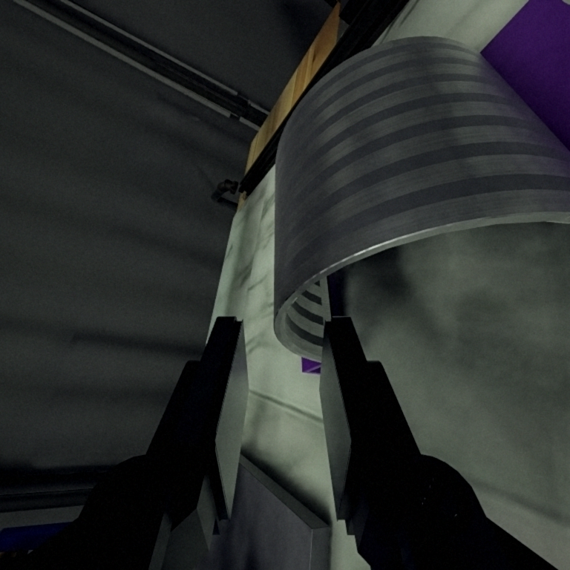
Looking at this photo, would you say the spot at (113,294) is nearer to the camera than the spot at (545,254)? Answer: no
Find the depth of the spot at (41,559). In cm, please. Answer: 3.9
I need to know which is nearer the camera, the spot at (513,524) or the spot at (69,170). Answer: spot at (513,524)
